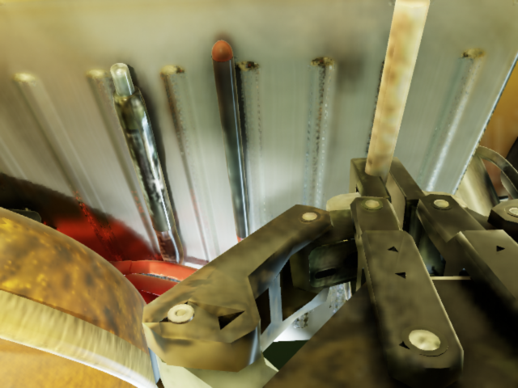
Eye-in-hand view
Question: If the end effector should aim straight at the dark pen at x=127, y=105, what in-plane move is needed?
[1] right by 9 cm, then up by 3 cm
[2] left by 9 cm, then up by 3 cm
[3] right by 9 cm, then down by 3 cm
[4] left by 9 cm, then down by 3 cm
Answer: 2

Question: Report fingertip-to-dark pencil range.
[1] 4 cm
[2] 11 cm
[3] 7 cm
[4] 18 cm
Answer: 3

